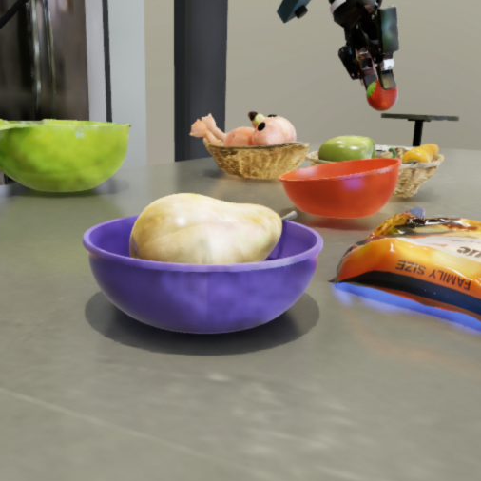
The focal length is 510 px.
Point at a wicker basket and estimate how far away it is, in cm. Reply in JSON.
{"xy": [251, 156], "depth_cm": 85.1}
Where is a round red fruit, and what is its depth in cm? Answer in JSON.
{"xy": [377, 97], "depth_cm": 73.9}
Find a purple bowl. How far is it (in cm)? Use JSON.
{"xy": [167, 304], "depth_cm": 24.6}
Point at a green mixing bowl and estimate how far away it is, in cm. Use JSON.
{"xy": [28, 143], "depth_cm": 60.8}
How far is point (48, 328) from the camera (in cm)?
27.2
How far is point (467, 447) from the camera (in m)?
0.188
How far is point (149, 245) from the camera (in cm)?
26.2
